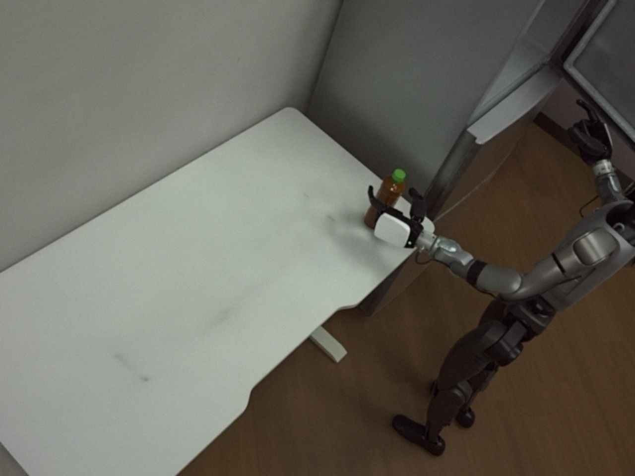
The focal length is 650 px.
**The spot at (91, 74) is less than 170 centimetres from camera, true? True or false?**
True.

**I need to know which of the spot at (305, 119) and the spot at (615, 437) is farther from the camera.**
The spot at (615, 437).

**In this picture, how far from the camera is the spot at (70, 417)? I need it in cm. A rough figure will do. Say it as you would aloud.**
One hundred thirty centimetres.

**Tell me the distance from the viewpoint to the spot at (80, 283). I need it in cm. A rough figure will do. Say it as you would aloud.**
One hundred forty-eight centimetres.

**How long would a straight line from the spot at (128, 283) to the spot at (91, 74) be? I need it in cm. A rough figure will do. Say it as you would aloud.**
Fifty centimetres.

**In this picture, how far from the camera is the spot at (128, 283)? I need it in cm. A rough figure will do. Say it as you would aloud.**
One hundred fifty-one centimetres.

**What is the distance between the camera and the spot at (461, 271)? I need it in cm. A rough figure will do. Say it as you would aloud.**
One hundred fifty-eight centimetres.

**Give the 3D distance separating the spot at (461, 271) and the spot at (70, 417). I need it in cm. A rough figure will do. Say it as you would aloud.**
Ninety-four centimetres.

